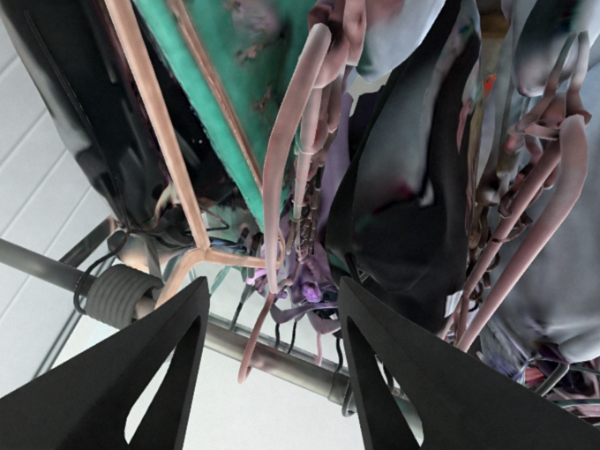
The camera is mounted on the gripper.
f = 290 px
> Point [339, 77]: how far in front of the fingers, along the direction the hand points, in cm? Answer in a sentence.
I'd say 6.3 centimeters.
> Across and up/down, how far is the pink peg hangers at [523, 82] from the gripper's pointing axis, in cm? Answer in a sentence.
Aligning the claw with the pink peg hangers at [523, 82] in gripper coordinates takes 14.3 centimeters to the right and 7.0 centimeters up.
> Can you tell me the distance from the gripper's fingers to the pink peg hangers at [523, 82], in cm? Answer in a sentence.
It measures 18.6 centimeters.
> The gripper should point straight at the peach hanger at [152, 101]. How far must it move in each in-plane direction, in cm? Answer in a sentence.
Shift it 7.6 centimeters to the left and 5.8 centimeters up.
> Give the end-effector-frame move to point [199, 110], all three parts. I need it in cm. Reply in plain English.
Roughly 6.3 centimeters to the left, 4.4 centimeters up and 17.1 centimeters forward.
